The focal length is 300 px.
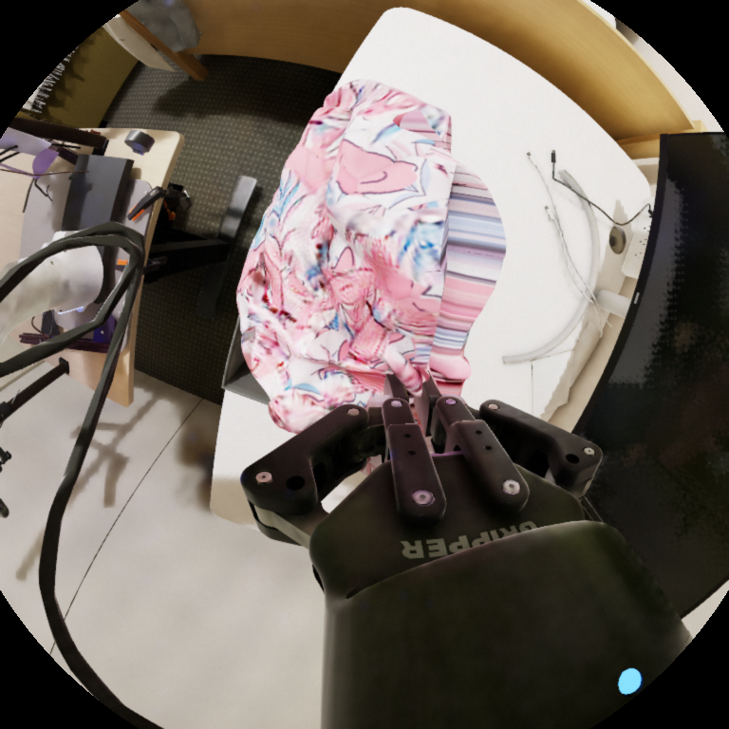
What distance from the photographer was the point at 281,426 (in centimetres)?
16.6

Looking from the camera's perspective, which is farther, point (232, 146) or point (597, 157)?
point (232, 146)

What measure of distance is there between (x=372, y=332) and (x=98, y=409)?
12.5 cm

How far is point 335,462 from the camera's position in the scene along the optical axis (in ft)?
0.397

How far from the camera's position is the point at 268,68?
0.805 metres

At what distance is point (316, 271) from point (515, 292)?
48.1 centimetres

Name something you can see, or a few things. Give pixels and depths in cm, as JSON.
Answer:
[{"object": "pink patterned cloth", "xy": [359, 216], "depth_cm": 10.9}]

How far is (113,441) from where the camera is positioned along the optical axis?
90.9cm

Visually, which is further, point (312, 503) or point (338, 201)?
point (338, 201)

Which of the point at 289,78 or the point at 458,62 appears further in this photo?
the point at 289,78

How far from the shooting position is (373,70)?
0.327 m

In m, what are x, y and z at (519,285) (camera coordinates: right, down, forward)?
(0.295, -0.151, 0.495)

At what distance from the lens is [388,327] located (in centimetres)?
14.1

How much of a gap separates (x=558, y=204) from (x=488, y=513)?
608 millimetres

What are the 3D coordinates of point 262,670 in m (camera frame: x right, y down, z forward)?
(-0.287, 0.862, 0.471)

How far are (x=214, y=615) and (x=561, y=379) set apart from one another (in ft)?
3.779

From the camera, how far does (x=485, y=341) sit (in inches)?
21.23

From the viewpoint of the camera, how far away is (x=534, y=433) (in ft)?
0.330
